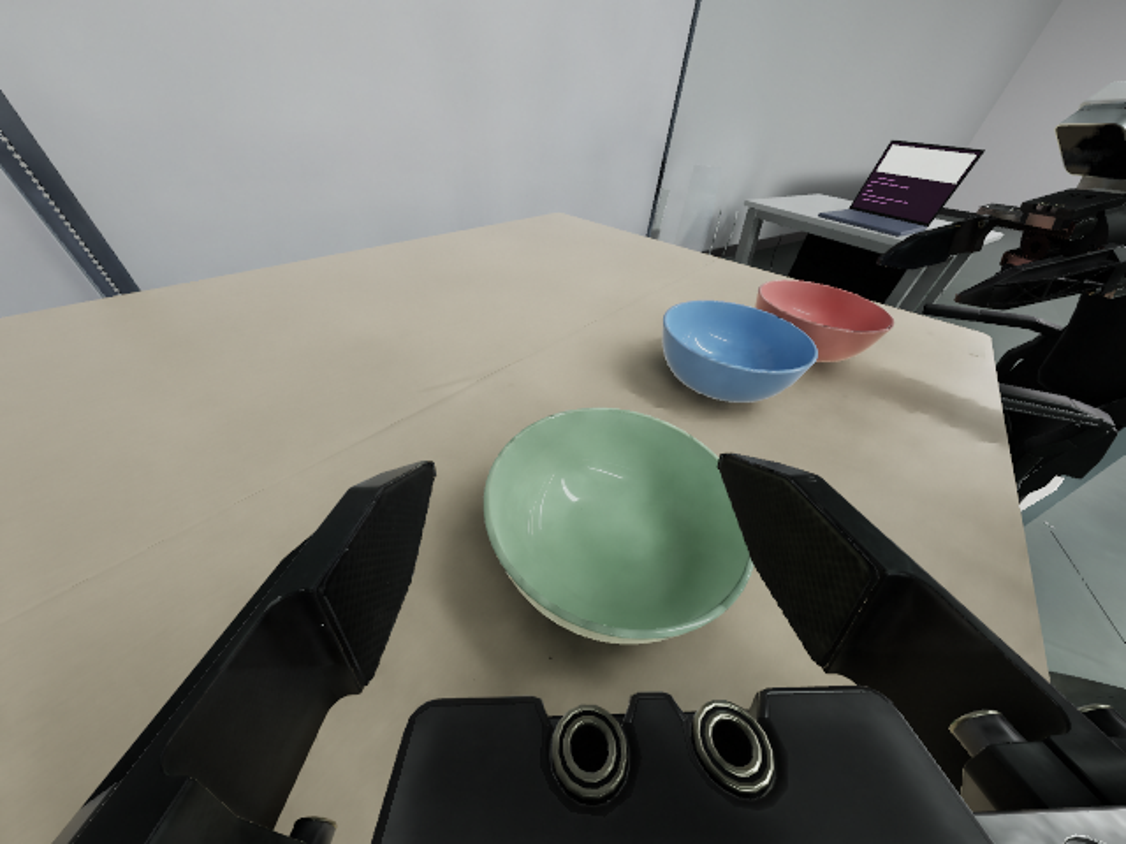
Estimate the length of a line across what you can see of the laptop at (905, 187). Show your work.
True span ≈ 30.0 cm
Opposite edges: (878, 160), (935, 217)
Span in the image = √((935 - 878)² + (217 - 160)²) = 81 px
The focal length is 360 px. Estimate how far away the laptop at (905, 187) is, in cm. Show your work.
Depth = focal length · true span / span in the image = 360 · 30.0 / 81 = 133.3 cm
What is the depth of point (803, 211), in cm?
137.3
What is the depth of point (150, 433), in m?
0.264
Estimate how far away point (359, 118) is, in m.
0.618
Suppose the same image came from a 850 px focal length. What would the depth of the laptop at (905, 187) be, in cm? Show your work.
Depth = focal length · true span / span in the image = 850 · 30.0 / 81 = 314.8 cm
